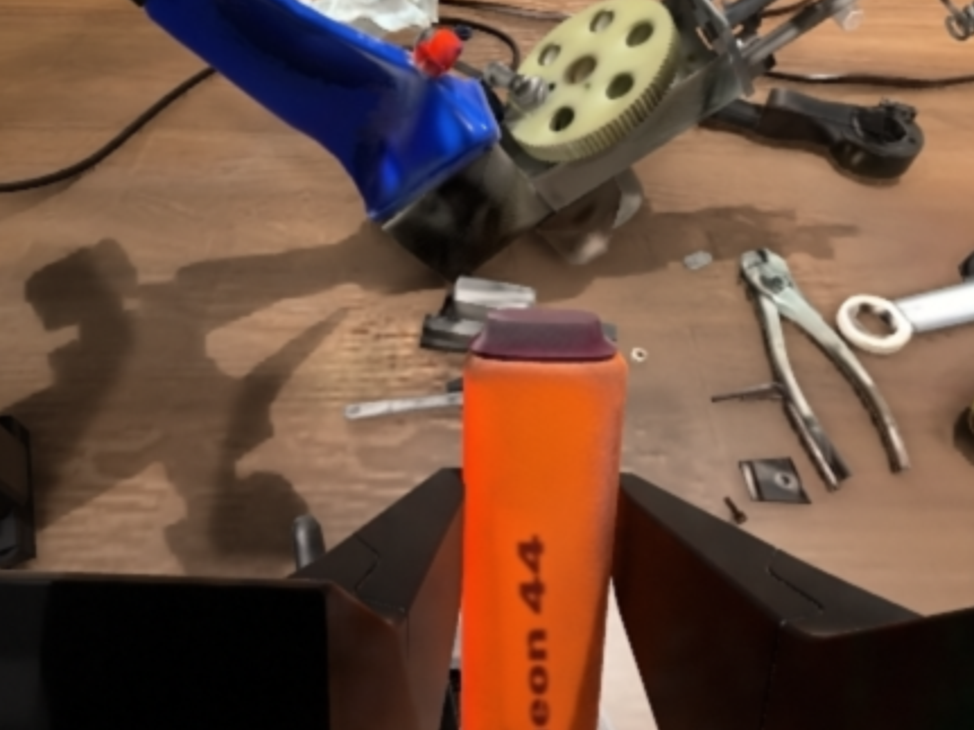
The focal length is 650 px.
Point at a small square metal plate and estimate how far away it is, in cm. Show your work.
Pixel: (767, 478)
Opposite edges: (743, 480), (801, 480)
Size in the image = 801 - 743 = 58 px
Actual size ~ 2.4 cm
Depth = focal length * actual size / size in the image = 650 * 2.4 / 58 = 26.9 cm
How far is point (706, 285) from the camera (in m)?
0.333
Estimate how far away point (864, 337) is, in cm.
30.6
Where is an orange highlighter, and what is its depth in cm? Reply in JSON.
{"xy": [536, 376], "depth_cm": 8.9}
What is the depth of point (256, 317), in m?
0.317
